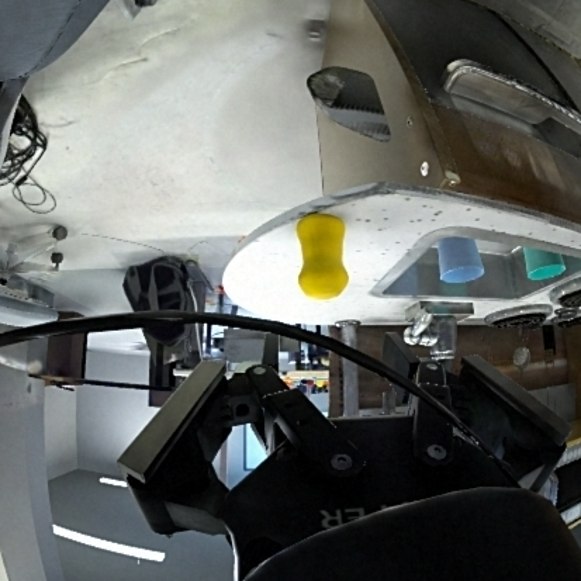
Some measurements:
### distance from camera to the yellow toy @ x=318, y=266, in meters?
approx. 0.183 m

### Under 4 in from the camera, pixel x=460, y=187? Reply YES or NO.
NO

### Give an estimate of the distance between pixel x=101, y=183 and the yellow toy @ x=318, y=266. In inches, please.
approx. 42.8 in

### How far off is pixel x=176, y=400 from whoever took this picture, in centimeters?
approx. 8.9 cm

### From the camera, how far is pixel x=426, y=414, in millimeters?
approx. 83 mm

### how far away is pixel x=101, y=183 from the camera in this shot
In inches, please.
approx. 37.0 in

